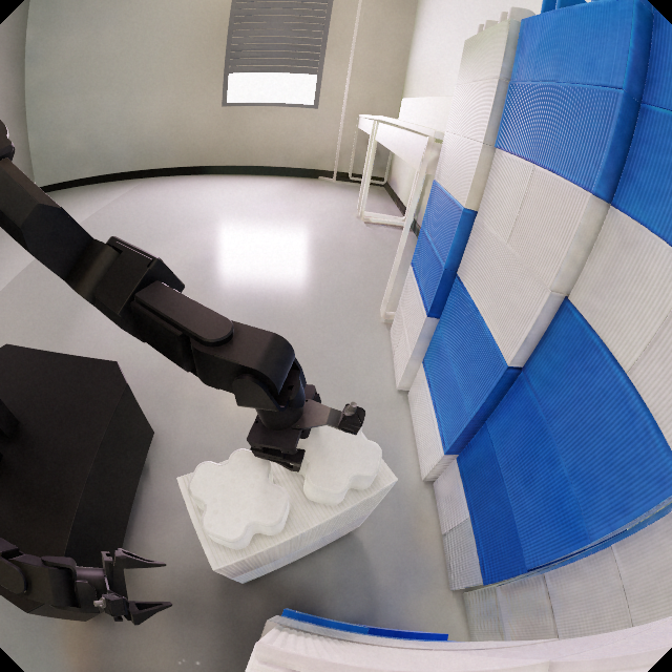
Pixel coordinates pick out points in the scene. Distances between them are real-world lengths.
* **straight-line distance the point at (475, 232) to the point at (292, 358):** 49.6 cm
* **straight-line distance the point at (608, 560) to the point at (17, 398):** 117.2 cm
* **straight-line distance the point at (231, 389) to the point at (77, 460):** 43.8 cm
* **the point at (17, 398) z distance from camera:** 48.0 cm
